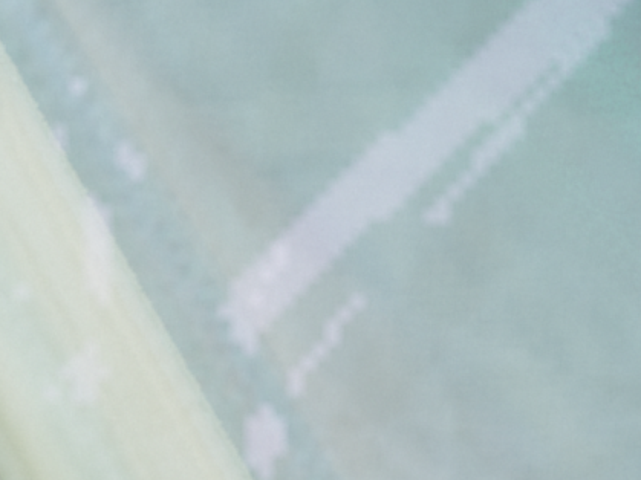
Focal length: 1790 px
1. In this picture, how far from the camera is the surface at (x=155, y=254)?
13.7 cm
2. Of the surface at (x=624, y=58) and the surface at (x=201, y=68), which one is farther from the camera?
the surface at (x=201, y=68)
3. I want to know how far the surface at (x=155, y=254) is from the surface at (x=465, y=14).
3.5 cm
4. Quick one: depth of the surface at (x=465, y=14)?
11.5 cm
5. What is the depth value of the surface at (x=627, y=445)?
11.1 cm
